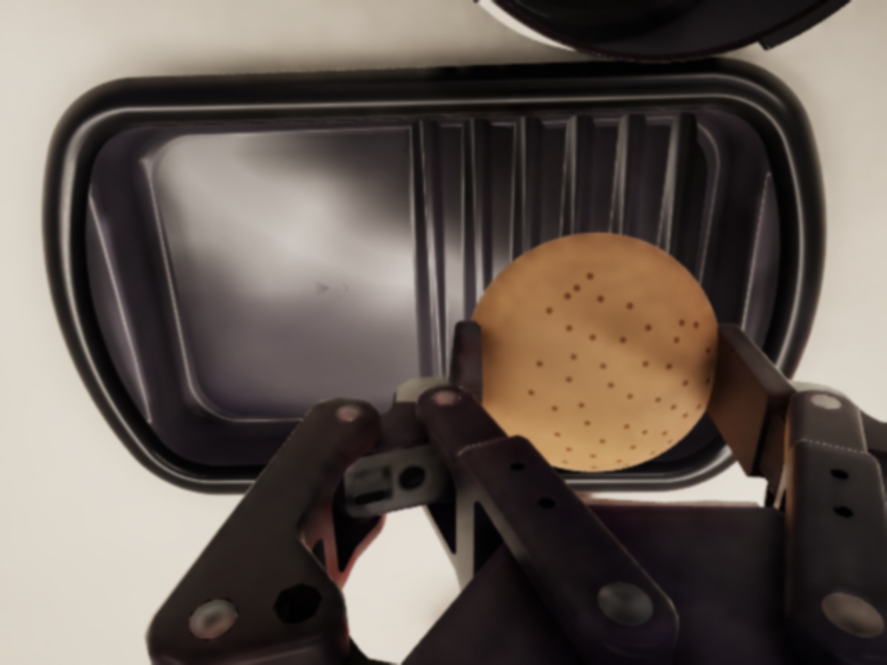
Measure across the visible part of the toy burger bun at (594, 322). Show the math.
Real size ~ 6.2 cm
Endpoints: (583, 233), (613, 469)
Size in pixels = sqrt((613 - 583)**2 + (469 - 233)**2) = 238 px
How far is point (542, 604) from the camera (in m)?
0.080
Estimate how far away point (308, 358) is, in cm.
25.1
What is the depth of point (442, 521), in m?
0.123
